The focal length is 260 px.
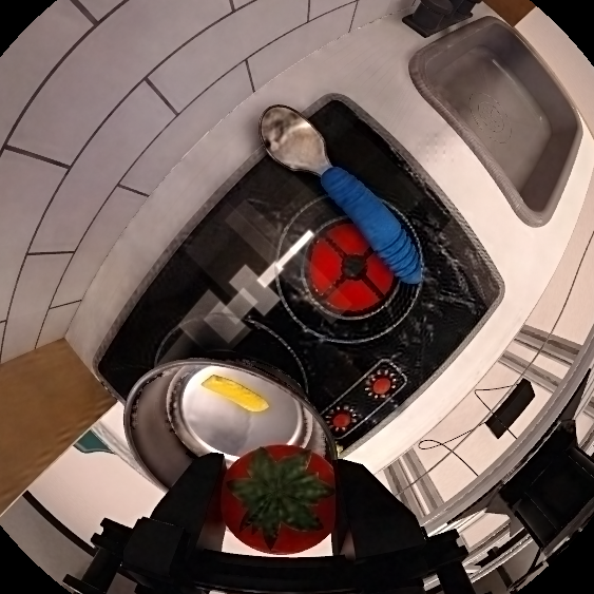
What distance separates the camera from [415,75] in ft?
0.405

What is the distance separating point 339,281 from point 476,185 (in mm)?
126

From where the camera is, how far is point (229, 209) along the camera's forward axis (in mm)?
140

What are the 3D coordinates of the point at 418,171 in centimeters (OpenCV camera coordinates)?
(7.7, -7.9, 13.7)

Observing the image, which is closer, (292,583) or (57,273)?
(292,583)

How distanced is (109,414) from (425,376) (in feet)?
0.842

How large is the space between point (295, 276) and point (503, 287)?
155 mm

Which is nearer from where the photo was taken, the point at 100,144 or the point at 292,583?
the point at 292,583

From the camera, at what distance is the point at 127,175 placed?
107mm

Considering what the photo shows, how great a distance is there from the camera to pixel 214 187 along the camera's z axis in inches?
5.57

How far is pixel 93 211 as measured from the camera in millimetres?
103

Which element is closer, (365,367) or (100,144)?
(100,144)

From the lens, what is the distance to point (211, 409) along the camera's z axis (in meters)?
0.153

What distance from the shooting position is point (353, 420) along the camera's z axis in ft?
0.535

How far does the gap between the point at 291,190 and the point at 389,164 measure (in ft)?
0.208

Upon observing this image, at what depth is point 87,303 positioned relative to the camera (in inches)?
5.96

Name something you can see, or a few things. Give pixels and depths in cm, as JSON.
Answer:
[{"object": "red strawberry", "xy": [302, 492], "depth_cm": 5.9}, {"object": "blue handled spoon", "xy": [280, 138], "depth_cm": 13.2}]

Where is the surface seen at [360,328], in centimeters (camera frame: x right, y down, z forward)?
(3.8, 1.9, 15.2)
